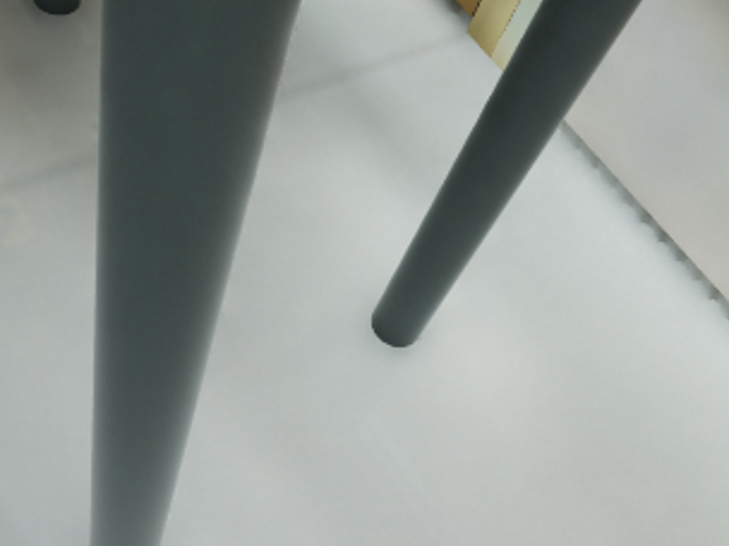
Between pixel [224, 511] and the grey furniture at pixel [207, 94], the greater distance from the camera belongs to pixel [224, 511].
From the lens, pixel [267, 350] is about 399 mm away.
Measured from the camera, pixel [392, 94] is 515 mm away.
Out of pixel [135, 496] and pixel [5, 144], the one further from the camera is pixel [5, 144].
